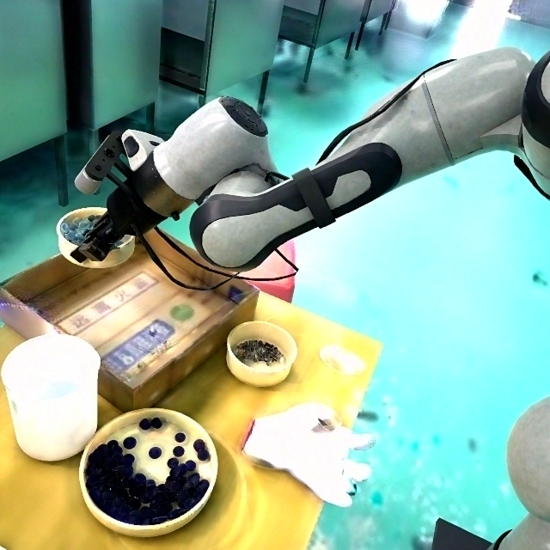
The scene depth at pixel (394, 101) is 56.2 centimetres.
In this image, the depth of pixel (61, 275) is roughly 96.1 centimetres.
Judging by eye, pixel (182, 370) is 85.1 centimetres from the camera.
Comparing how far the white glove seen at (307, 446) and pixel (392, 134) are from the camera, the nearer is pixel (392, 134).
The white plastic cup seen at (61, 394) appears at a camera distance of 78.4 centimetres.
